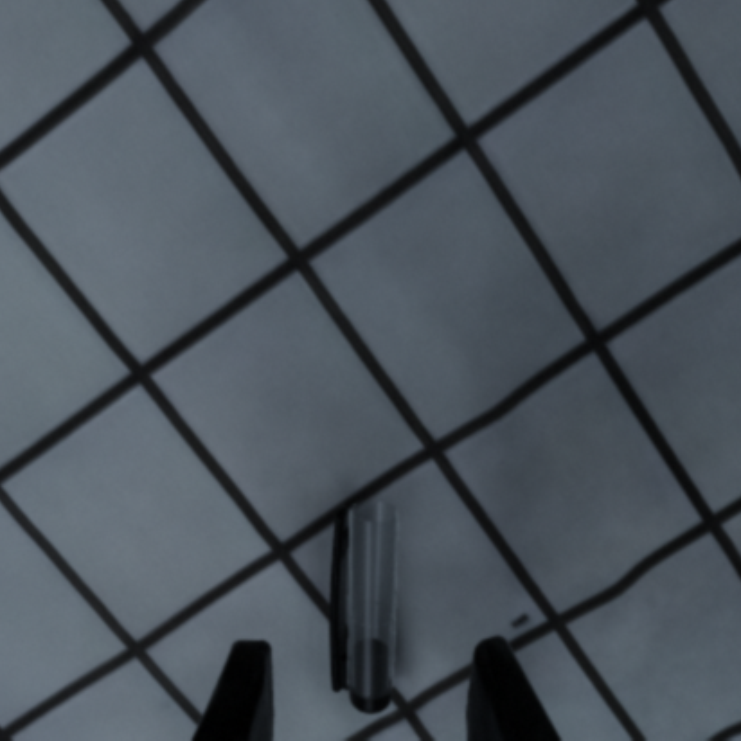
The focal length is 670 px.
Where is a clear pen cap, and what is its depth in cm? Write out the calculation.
Pixel: (371, 592)
Opposite edges: (359, 710), (366, 500)
Size in pixels = sqrt((366 - 359)^2 + (710 - 500)^2) = 210 px
Real size: about 4.3 cm
Distance = focal length * real size / size in pixels = 670 * 4.3 / 210 = 13.7 cm
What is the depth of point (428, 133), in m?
0.12
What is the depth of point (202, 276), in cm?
12.9
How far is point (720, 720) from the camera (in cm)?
14.9
